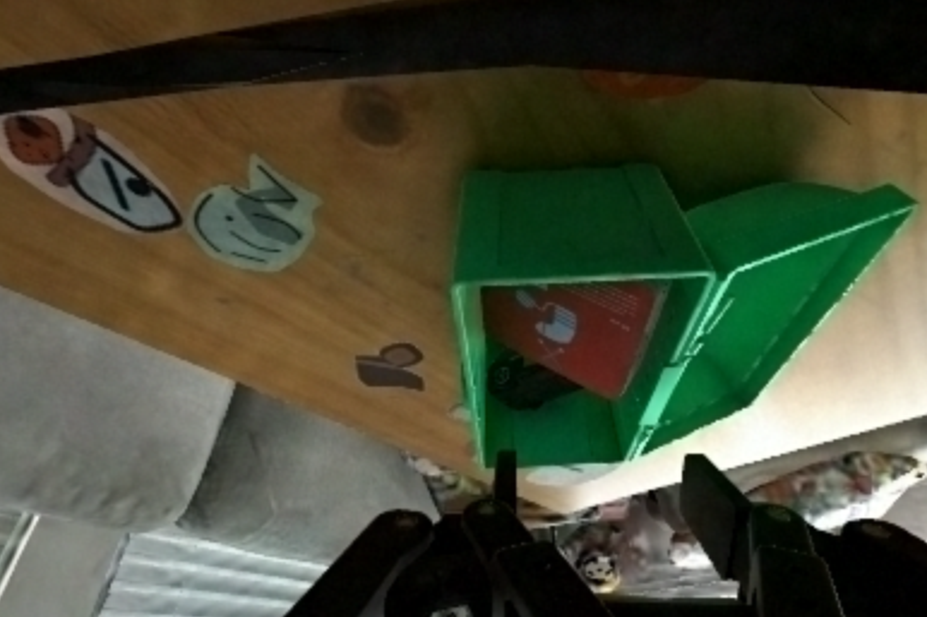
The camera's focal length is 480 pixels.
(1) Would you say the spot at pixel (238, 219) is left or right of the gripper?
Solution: Hmm, left.
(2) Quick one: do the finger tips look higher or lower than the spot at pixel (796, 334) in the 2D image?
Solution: The finger tips are lower in the 2D image.
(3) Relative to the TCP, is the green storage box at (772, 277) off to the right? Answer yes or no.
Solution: Yes.
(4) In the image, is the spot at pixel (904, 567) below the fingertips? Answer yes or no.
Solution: Yes.
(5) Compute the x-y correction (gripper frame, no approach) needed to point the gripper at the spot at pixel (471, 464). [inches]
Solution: To center the spot at pixel (471, 464) on the tool axis, the gripper moves 2.5 inches to the left and 3.9 inches down.
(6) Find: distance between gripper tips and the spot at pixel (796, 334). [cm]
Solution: 12.8 centimeters, roughly.
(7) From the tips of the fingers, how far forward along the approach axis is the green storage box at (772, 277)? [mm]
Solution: The green storage box at (772, 277) is 69 millimeters ahead.
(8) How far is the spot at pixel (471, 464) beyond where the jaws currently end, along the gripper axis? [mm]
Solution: 214 millimeters more.
